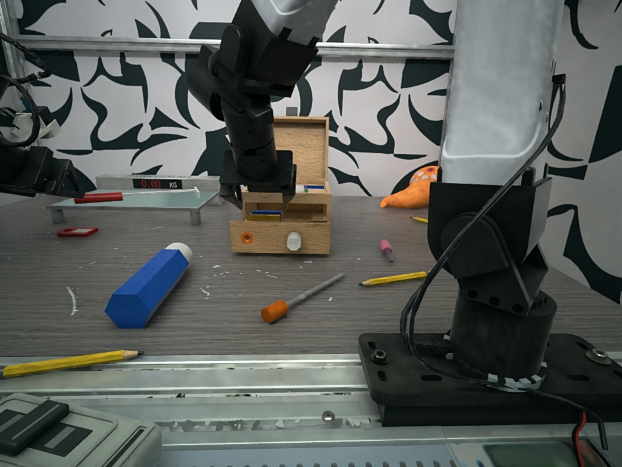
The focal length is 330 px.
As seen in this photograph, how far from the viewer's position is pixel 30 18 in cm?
85.4

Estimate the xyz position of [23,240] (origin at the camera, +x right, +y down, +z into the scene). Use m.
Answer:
(-0.499, 0.012, 0.566)

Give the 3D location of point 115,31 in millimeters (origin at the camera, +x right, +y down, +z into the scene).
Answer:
(-522, -537, 868)

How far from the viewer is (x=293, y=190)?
0.460m

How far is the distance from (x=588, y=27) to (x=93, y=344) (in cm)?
80.7

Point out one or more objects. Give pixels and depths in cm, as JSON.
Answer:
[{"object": "pencil", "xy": [48, 366], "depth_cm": 27.2}, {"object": "red tag", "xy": [81, 230], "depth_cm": 60.2}, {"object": "rod", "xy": [280, 309], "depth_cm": 34.9}, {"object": "blue hexagonal prism", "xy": [155, 275], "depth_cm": 36.2}]

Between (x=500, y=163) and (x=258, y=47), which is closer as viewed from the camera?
(x=500, y=163)

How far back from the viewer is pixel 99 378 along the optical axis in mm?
269

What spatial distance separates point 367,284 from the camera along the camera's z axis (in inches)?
16.83

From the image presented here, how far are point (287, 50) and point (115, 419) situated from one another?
0.332m

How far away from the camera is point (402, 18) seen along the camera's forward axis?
2.885ft

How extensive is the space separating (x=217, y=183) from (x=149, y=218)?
7.15 inches

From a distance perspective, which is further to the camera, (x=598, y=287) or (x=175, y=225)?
(x=175, y=225)

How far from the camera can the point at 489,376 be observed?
0.740ft

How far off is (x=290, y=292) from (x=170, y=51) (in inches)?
31.37

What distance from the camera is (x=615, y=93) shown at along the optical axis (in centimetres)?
47.5

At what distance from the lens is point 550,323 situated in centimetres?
21.7

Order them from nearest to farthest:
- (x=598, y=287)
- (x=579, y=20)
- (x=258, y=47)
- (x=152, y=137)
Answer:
(x=258, y=47) → (x=598, y=287) → (x=579, y=20) → (x=152, y=137)
